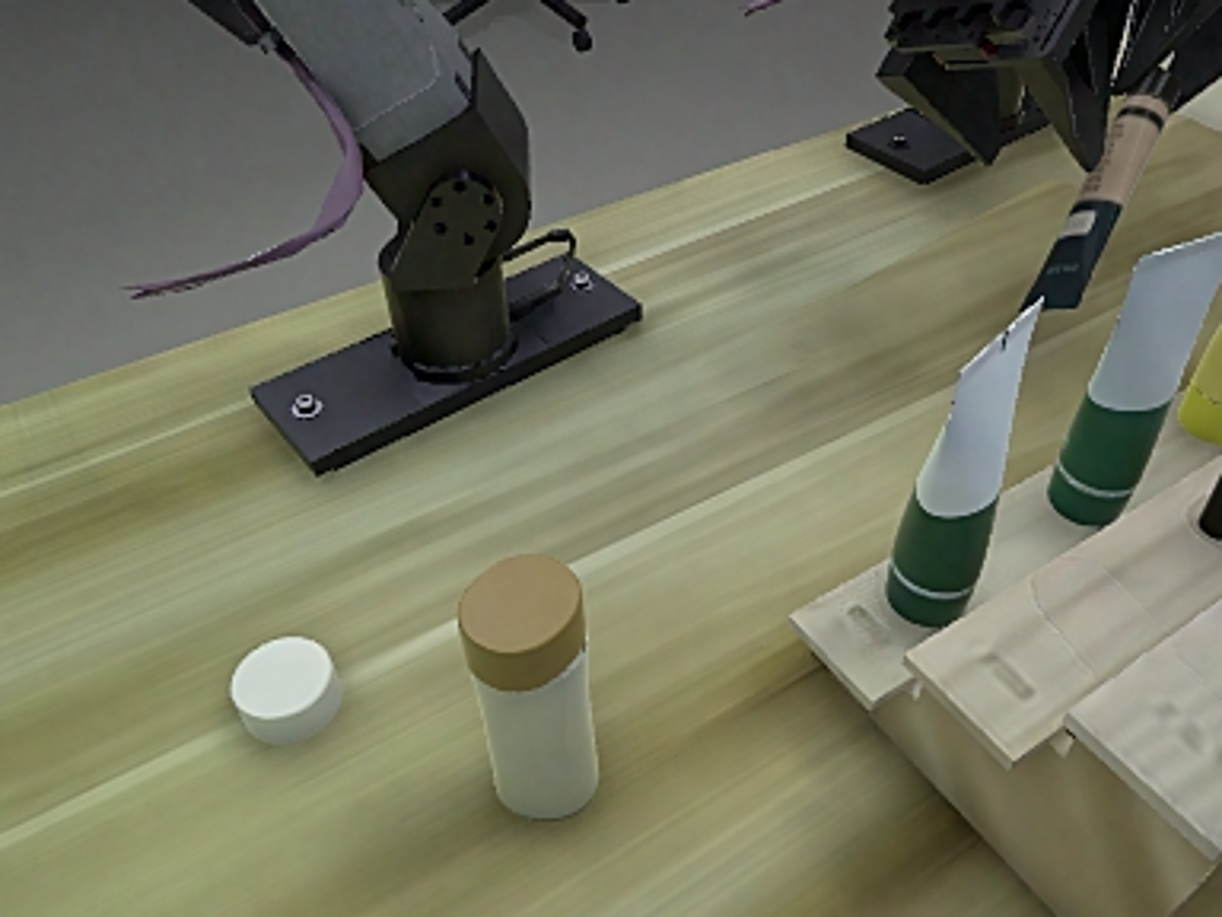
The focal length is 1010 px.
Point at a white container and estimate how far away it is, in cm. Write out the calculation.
Position in the image: (545, 746)
Edge pixels: (487, 744), (591, 722)
Size in the image = sqrt((591 - 487)^2 + (744 - 722)^2) = 106 px
True size ≈ 3.6 cm
Distance = focal length * true size / size in the image = 1010 * 3.6 / 106 = 34.3 cm
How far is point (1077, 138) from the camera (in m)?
0.461
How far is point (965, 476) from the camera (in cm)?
33.2
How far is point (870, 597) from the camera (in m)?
0.402
